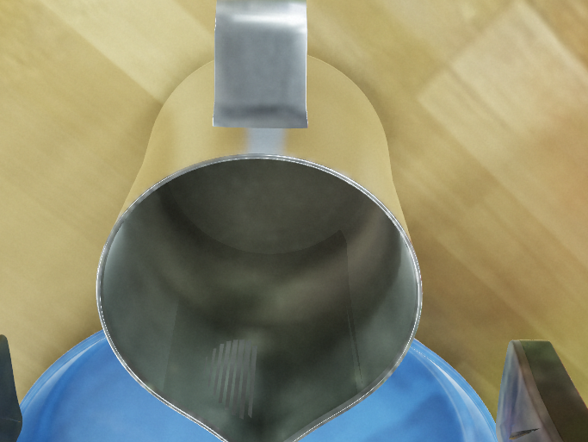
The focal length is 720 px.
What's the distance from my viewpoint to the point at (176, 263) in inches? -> 8.1
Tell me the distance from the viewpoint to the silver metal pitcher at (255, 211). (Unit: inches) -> 9.1
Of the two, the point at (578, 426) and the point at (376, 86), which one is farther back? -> point at (376, 86)
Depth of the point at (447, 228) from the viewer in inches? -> 9.3
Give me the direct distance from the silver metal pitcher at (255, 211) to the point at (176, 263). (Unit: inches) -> 1.4
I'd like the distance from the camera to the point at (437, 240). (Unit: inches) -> 9.4
